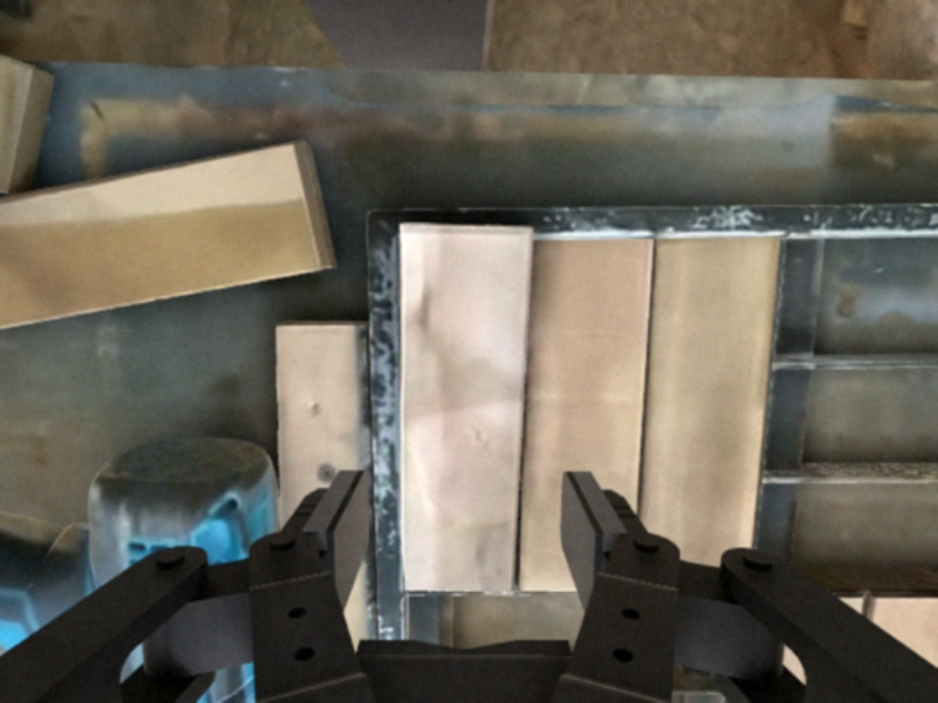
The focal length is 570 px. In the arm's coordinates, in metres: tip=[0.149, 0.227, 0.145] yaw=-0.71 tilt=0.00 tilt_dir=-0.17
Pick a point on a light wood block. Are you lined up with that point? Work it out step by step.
Light wood block: at (459, 325)
Going straight down, the gripper lands at: (465, 432)
Gap right in the picture: about -0.003 m
Gap up in the picture: about 0.041 m
Picture right, in the arm's axes = (cos(yaw), sin(yaw)) = (cos(-0.71), sin(-0.71)) = (0.758, -0.652)
Picture up, in the arm's axes = (-sin(yaw), cos(yaw)) = (0.652, 0.758)
Move = gap right * picture right + gap up * picture up = -0.003 * (0.758, -0.652) + 0.041 * (0.652, 0.758) = (0.024, 0.033) m
New position = tip + move = (0.149, 0.227) + (0.024, 0.033) = (0.173, 0.260) m
Length of the move = sqrt(0.024^2 + 0.033^2) = 0.041 m
Lined up (within 0.02 m)? 0.041 >= 0.02, so no
